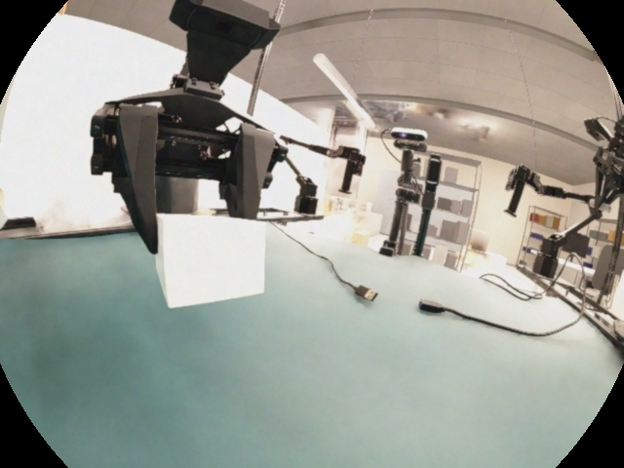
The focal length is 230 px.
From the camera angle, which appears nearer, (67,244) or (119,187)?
(119,187)

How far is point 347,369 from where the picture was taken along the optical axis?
14.6 cm

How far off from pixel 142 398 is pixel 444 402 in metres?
0.186

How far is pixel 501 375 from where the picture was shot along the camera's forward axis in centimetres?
12.8

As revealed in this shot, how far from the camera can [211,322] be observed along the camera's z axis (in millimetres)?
171

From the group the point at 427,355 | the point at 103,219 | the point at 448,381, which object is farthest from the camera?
the point at 103,219

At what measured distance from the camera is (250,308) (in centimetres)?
20.8

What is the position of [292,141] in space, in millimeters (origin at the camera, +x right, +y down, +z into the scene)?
(-84, -385, 919)

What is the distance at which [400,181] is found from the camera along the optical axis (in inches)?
19.74

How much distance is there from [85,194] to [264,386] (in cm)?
46.6

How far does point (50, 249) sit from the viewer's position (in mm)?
173

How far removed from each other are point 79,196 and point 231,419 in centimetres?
46.3

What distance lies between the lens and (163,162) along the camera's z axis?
140 millimetres

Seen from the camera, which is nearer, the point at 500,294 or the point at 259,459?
the point at 259,459

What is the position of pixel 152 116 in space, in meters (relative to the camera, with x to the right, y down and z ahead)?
(-0.091, -0.067, 0.099)

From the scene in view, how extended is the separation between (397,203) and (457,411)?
18.05 inches

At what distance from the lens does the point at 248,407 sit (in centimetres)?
10.0

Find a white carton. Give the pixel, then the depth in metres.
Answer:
[236, 250], 0.091 metres
